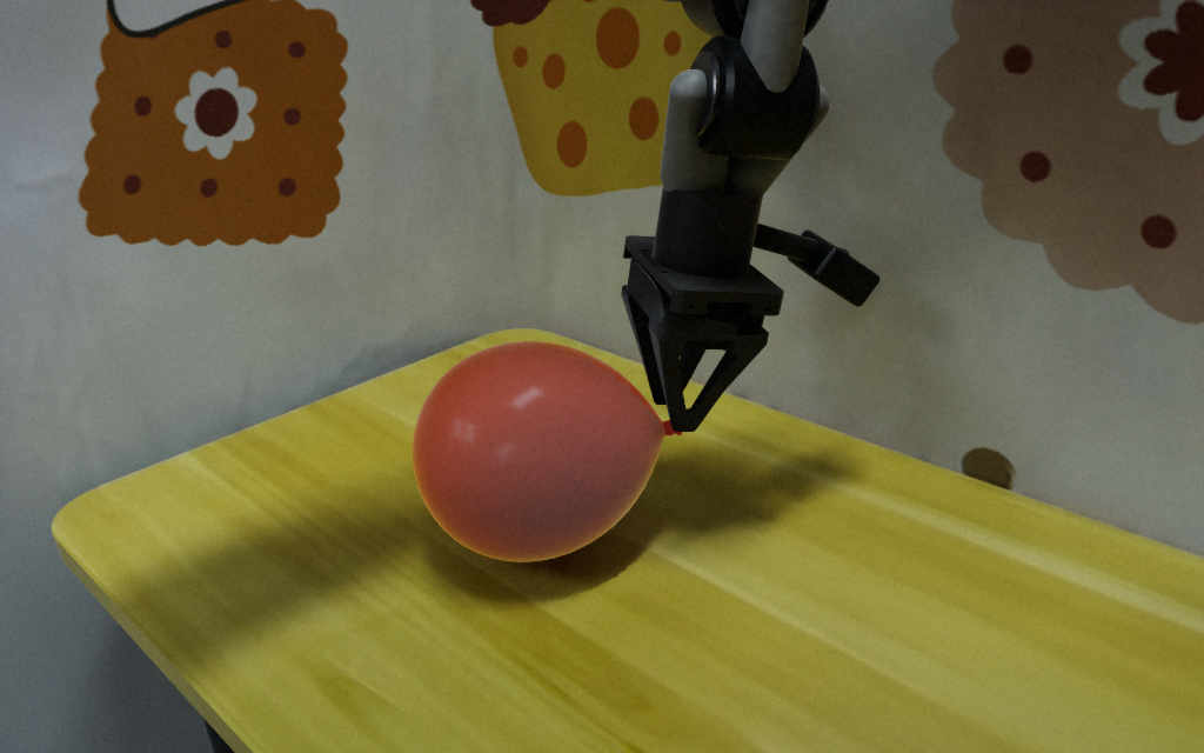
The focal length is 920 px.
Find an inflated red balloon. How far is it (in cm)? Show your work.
Pixel: (564, 447)
Edges: (448, 534), (611, 366)
Apparent size = √((611 − 448)² + (534 − 366)²) = 234 px
Real size ≈ 13.4 cm
Depth = focal length × real size / apparent size = 920 × 13.4 / 234 = 52.7 cm
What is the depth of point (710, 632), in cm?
50.3
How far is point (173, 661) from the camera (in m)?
0.499
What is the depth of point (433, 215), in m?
0.815
